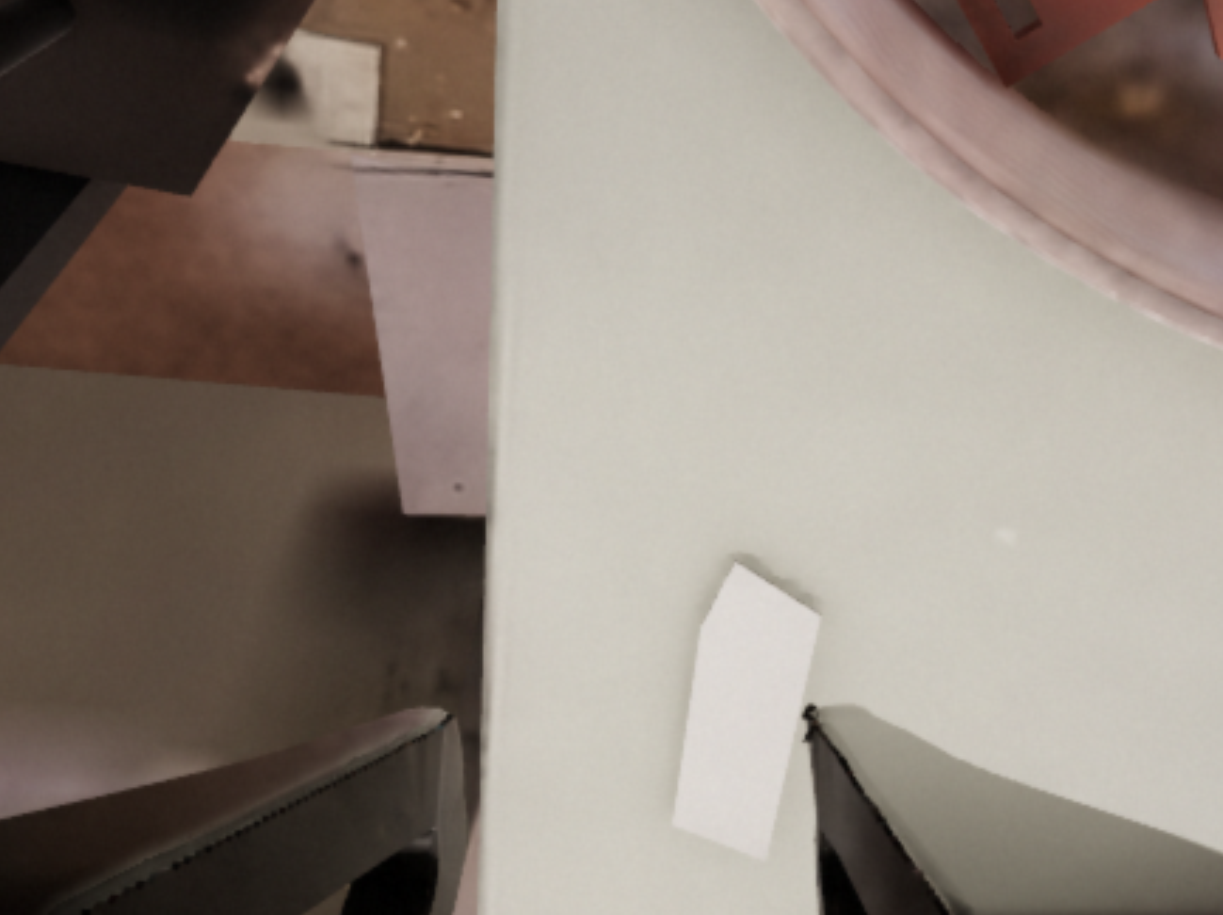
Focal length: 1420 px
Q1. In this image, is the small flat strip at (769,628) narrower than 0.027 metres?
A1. yes

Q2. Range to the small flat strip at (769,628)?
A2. 0.199 metres

